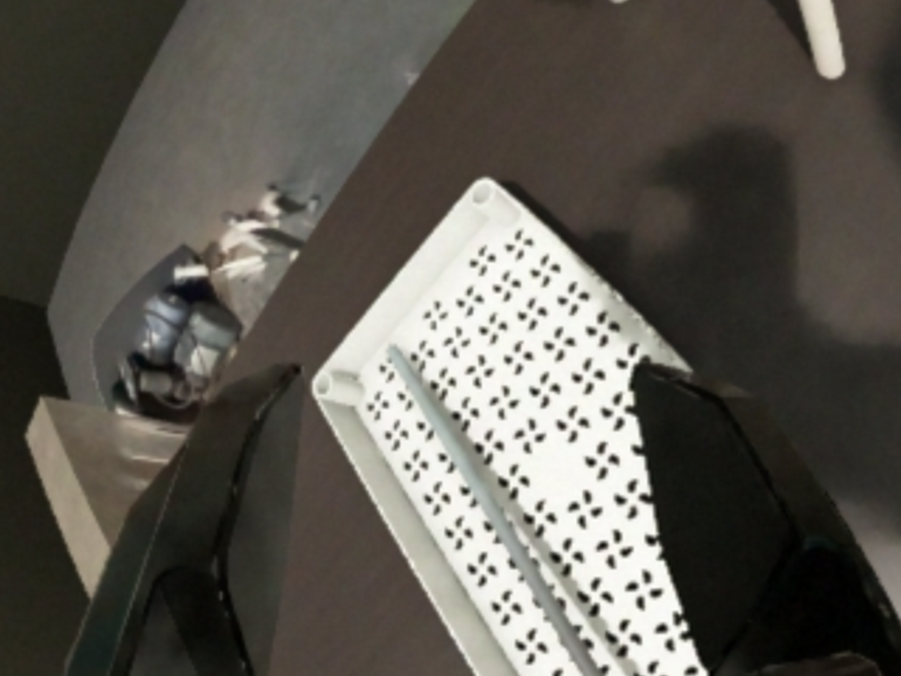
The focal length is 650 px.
<question>From the fingertips, how far forward (along the gripper axis) is the white perforated panel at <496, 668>?</question>
<answer>9.0 cm</answer>
<question>Determine the axial distance between the fingertips and the grey rod at <558, 612>.</question>
<answer>9.0 cm</answer>
<question>how far left-right is the grey rod at <558, 612> relative to the hand</question>
<answer>Right: 6.5 cm</answer>
